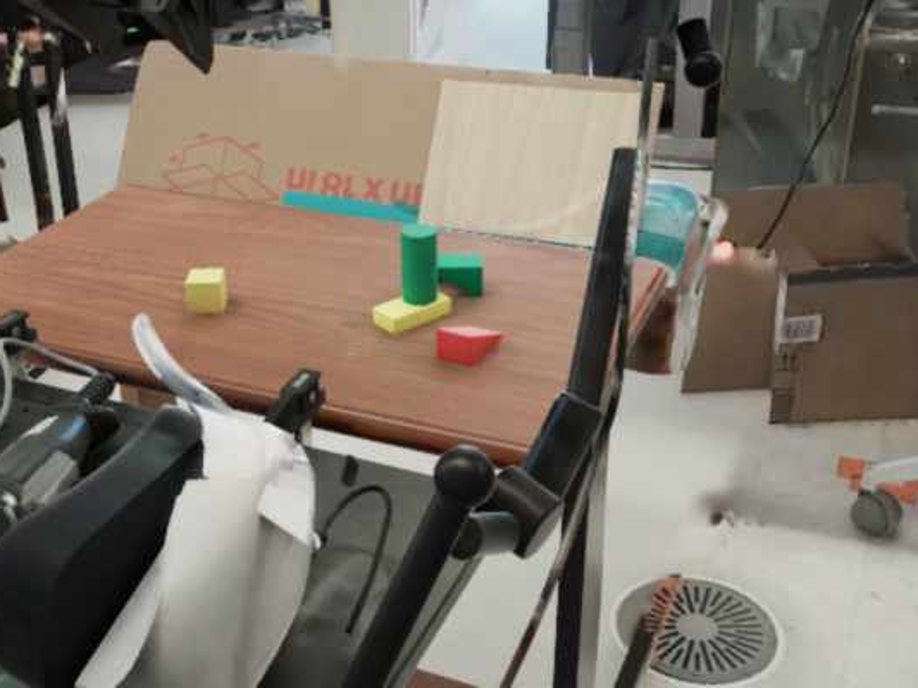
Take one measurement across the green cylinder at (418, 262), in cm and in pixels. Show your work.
True size ≈ 6.6 cm
Edges: (418, 224), (418, 305)
Apparent size = 305 − 224 = 81 px
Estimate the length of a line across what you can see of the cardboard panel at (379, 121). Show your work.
True size ≈ 15.1 cm
Edges: (373, 201), (385, 58)
Apparent size = √((385 − 373)² + (201 − 58)²) = 144 px
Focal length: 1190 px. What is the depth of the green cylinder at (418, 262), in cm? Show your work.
Distance = focal length × true size ÷ apparent size = 1190 × 6.6 ÷ 81 = 97.0 cm
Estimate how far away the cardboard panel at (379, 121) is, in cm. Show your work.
Distance = focal length × true size ÷ apparent size = 1190 × 15.1 ÷ 144 = 124.8 cm
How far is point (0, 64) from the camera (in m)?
2.264
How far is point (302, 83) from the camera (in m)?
1.292
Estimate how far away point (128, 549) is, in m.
0.543
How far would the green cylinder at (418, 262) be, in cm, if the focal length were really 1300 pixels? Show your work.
Distance = focal length × true size ÷ apparent size = 1300 × 6.6 ÷ 81 = 105.9 cm
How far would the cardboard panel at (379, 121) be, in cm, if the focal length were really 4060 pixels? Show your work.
Distance = focal length × true size ÷ apparent size = 4060 × 15.1 ÷ 144 = 425.7 cm
